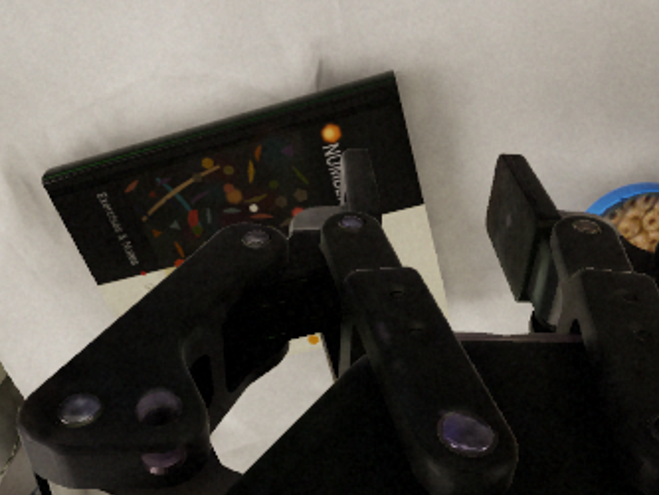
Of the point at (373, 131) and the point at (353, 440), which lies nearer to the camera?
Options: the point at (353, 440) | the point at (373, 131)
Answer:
the point at (353, 440)
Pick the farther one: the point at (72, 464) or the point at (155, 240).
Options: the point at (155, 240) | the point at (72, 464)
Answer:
the point at (155, 240)
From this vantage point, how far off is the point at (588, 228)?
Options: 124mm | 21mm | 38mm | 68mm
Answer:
124mm
